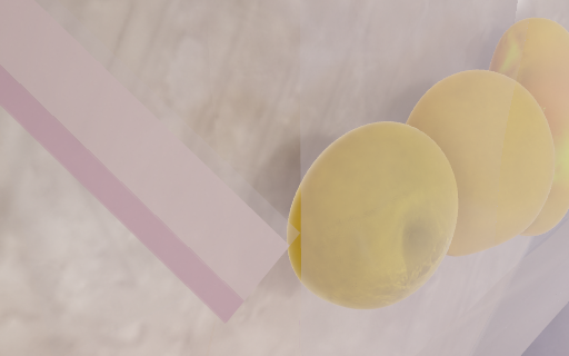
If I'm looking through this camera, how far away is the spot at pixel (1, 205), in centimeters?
About 17.9 centimeters from the camera.

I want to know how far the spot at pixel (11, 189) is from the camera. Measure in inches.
Somewhere near 7.1 inches.

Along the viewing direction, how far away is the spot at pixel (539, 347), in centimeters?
That's 47.8 centimeters.

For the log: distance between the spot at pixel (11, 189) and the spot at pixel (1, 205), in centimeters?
Close to 0.6 centimeters.

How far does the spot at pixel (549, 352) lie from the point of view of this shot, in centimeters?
I'd estimate 47.2 centimeters.

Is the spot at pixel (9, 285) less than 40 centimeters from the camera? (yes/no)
Yes.

